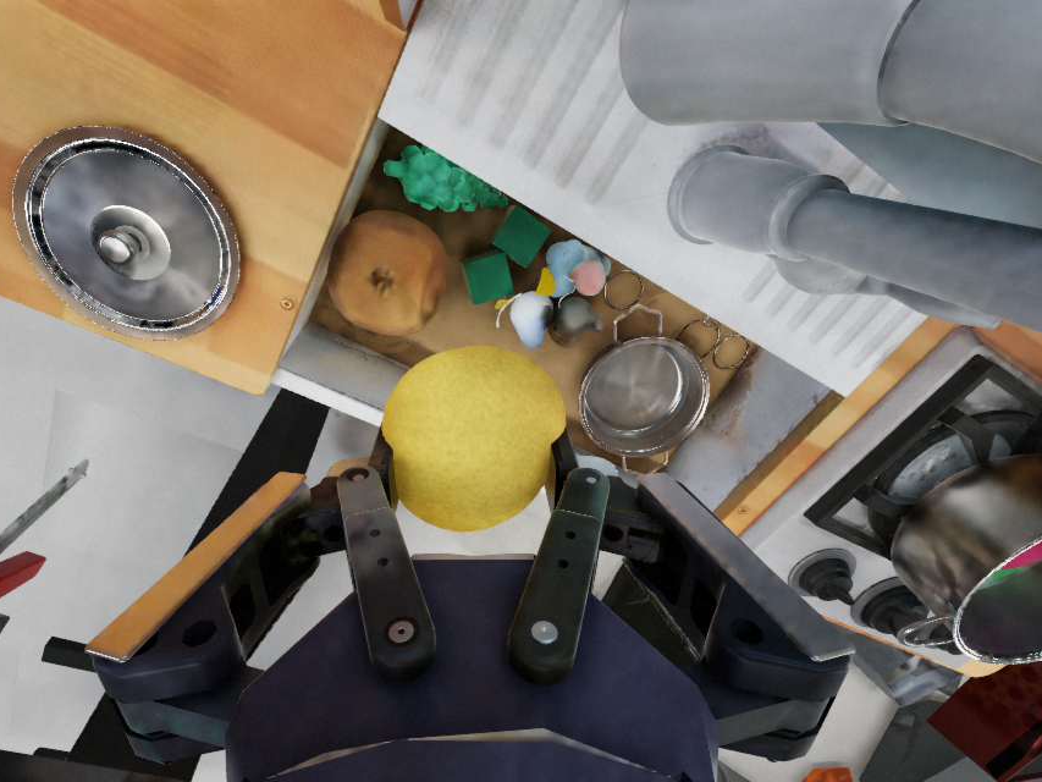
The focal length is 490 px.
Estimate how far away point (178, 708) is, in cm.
8.7
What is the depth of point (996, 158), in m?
0.132
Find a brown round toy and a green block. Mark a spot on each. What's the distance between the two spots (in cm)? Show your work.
Brown round toy: pixel (403, 260), depth ≈ 29.1 cm
Green block: pixel (521, 238), depth ≈ 32.5 cm
Difference in the image plane ≈ 7.7 cm
Depth difference = 32.5 - 29.1 = 3.4 cm
Total distance = √(difference in the image plane² + depth difference²) = √(7.7² + 3.4²) = 8.4 cm
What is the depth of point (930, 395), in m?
0.299
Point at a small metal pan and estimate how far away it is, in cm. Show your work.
Pixel: (632, 386)
Edges: (593, 440), (685, 344)
Apparent size = √((685 - 593)² + (440 - 344)²) = 133 px
Actual size ≈ 9.9 cm
Depth = focal length · actual size / apparent size = 490 · 9.9 / 133 = 36.5 cm
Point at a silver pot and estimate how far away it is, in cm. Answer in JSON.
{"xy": [994, 497], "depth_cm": 27.5}
